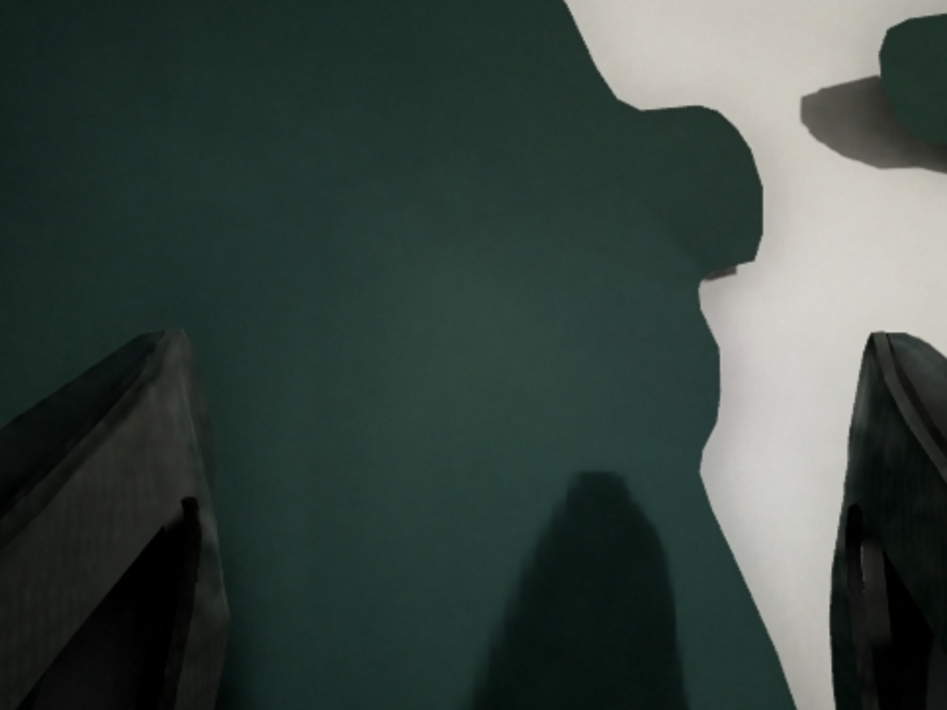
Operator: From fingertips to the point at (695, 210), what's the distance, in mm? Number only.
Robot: 57
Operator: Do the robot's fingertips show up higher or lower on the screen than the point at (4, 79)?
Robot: lower
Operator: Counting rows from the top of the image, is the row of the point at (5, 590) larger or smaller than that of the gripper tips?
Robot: larger
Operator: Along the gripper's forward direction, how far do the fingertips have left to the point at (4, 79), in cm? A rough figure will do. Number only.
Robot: 6
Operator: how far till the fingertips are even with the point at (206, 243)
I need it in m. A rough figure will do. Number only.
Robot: 0.04
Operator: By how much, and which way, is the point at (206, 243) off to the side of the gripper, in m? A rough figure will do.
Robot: 0.03 to the left
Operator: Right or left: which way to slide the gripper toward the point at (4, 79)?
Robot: left
